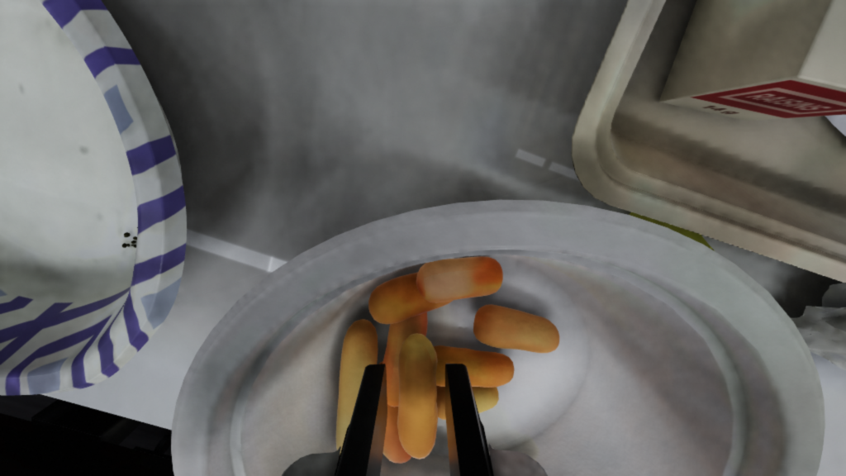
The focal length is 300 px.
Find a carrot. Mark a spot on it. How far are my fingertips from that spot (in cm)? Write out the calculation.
Where the fingertips would meet: pixel (417, 389), depth ≈ 9.8 cm
Carrot: pixel (423, 399), depth ≈ 10.0 cm
Forward = object depth − fingertip depth = 10.0 − 9.8 = 0.2 cm
Right of the fingertips ≈ 0.2 cm
Down from the fingertips ≈ 0.5 cm
Total distance = √(forward² + right² + down²) = √(0.2² + 0.2² + 0.5²) = 0.6 cm
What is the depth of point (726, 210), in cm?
7.7
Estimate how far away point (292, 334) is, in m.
0.07
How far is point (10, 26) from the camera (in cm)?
9.5
